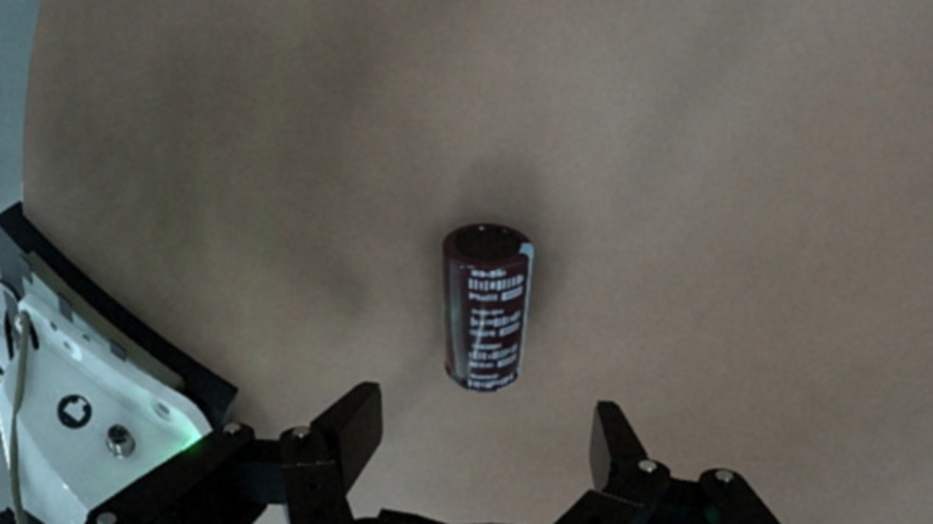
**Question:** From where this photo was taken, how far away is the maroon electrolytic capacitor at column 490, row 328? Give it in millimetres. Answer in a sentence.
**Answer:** The distance between the lens and the maroon electrolytic capacitor at column 490, row 328 is 161 mm.

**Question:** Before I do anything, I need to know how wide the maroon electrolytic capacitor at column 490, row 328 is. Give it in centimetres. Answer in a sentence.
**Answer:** Edge to edge, the maroon electrolytic capacitor at column 490, row 328 spans 3.1 cm.

